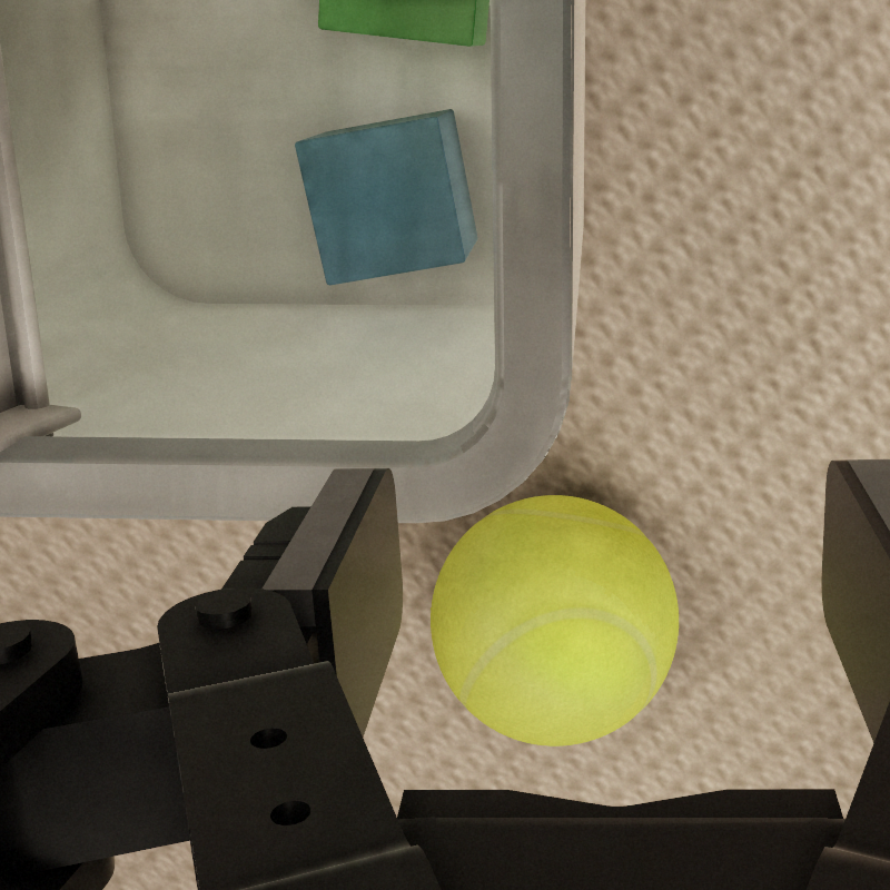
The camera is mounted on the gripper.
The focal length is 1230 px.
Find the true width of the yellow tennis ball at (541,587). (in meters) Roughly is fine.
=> Somewhere near 0.06 meters.
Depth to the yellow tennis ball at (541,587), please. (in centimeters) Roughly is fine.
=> Looks like 30 centimeters.
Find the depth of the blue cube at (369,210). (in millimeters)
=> Maybe 297 millimeters.
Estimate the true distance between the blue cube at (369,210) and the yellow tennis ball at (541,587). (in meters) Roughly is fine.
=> approx 0.10 meters
